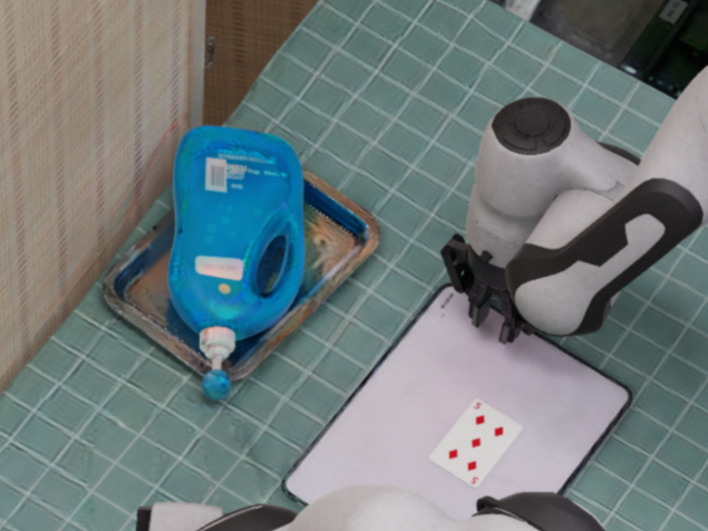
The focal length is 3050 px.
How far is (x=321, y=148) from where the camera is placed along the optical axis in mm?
3174

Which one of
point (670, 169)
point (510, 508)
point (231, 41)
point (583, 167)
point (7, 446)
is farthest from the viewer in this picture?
point (231, 41)

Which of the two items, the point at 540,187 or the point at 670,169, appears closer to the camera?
the point at 670,169

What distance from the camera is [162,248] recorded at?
3.09 m

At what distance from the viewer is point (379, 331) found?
305.6 cm

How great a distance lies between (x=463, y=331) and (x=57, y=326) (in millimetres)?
414

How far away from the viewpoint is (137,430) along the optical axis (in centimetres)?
297.7

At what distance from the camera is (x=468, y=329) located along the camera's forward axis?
10.033 feet

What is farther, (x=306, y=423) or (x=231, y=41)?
(x=231, y=41)

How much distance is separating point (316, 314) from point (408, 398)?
13.5cm

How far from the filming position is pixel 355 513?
2.27 meters

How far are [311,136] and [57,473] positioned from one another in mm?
477

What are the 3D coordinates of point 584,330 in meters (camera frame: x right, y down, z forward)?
(0.206, 0.058, 2.718)

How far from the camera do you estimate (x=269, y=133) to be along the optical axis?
3181 millimetres

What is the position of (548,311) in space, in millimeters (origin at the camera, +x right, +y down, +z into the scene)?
(172, 41, 2703)

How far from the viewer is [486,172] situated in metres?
2.76

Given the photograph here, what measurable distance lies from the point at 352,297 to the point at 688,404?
1.158 feet

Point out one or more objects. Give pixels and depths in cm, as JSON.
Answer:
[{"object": "blue detergent bottle", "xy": [224, 297], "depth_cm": 299.4}, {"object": "playing card", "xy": [475, 461], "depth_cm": 297.4}]
